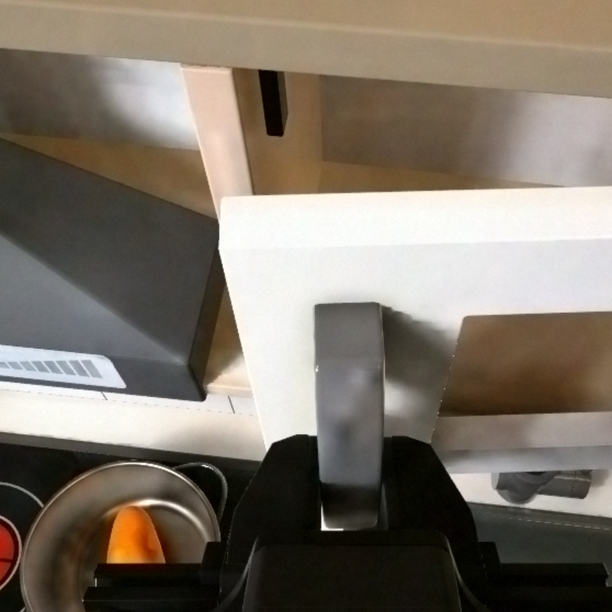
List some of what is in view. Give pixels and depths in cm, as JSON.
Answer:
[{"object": "microwave door", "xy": [391, 327], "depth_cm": 14.2}]

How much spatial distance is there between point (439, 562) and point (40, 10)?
118mm

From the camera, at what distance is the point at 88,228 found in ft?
0.786

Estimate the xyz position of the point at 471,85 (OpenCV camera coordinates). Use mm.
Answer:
(31, -40, 134)

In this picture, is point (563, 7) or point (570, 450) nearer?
point (563, 7)

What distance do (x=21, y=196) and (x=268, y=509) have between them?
0.152 metres

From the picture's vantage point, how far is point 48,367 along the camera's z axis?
243mm

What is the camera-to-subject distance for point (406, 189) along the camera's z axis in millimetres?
288

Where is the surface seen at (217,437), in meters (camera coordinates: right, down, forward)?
(-0.065, 0.098, 0.516)

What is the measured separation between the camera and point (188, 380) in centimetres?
23.6

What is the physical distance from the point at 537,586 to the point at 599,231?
0.219 ft

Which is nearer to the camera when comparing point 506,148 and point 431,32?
point 431,32

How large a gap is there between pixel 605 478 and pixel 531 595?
40.7 cm

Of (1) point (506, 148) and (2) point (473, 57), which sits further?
(1) point (506, 148)

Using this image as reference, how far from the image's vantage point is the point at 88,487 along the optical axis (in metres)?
0.455

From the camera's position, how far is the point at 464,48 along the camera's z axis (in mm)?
128

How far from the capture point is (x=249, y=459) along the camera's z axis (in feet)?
1.657

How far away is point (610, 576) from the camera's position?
0.495 meters
